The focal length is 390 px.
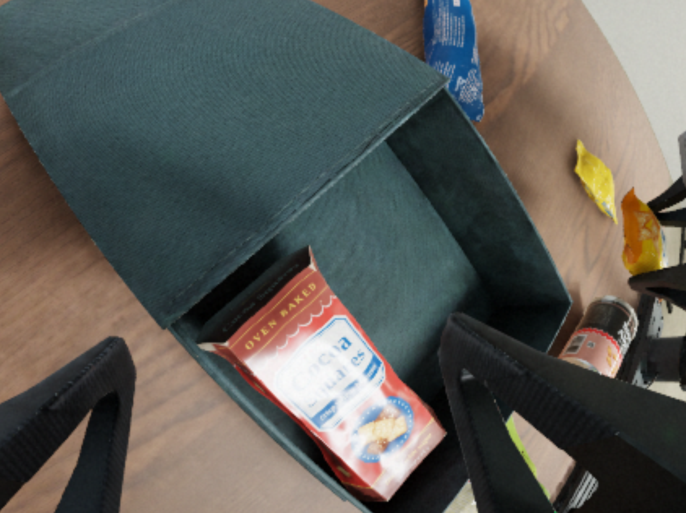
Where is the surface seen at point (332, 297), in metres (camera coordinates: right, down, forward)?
(-0.005, 0.020, 0.188)

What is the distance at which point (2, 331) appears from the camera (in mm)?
150

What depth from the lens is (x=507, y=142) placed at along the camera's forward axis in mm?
357

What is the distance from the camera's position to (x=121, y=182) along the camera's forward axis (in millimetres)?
145

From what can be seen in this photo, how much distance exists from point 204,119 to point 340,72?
0.261 feet

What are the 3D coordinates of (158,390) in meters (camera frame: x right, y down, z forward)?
(-0.098, 0.077, 0.191)

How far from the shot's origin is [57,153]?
145 mm

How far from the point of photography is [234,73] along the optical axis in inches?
7.19

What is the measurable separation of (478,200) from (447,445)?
161mm

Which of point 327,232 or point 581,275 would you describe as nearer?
point 327,232

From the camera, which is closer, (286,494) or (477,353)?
(477,353)

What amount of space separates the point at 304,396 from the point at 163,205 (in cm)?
10.9

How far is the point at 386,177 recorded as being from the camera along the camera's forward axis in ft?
0.90

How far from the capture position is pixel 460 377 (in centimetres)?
9.5

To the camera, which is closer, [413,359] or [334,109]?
[334,109]

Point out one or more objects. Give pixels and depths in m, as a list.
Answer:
- yellow packet (599, 193): 0.423 m

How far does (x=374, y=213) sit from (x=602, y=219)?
0.38 metres

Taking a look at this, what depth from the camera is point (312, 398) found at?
7.16 inches
